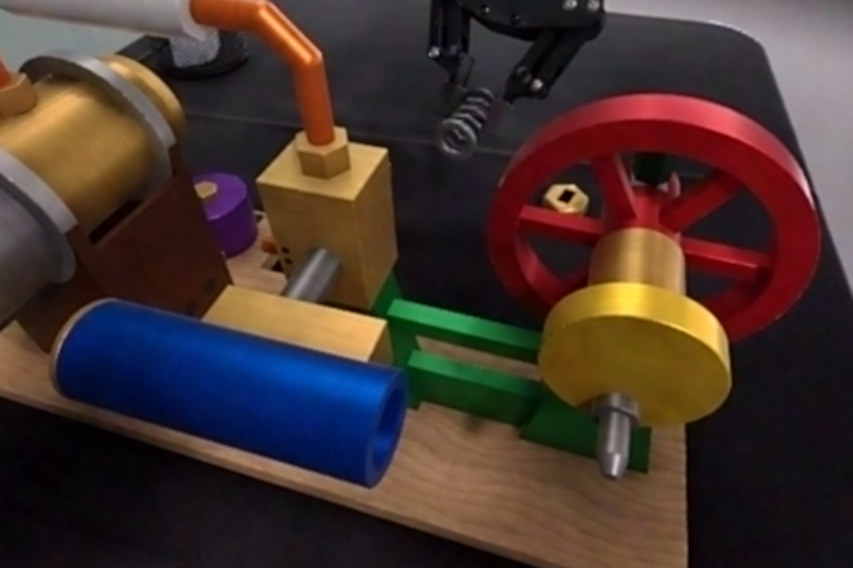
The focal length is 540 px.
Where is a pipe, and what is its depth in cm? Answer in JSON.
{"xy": [171, 9], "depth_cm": 13.0}
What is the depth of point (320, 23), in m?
0.560
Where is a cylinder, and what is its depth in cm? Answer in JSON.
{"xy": [320, 418], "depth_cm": 12.0}
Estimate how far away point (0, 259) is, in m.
0.160
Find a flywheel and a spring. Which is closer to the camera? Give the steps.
Flywheel: pixel (793, 267), depth ≈ 16.1 cm
Spring: pixel (467, 133), depth ≈ 25.5 cm
Comparison: 16.1 < 25.5
Closer: flywheel
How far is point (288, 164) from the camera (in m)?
0.159
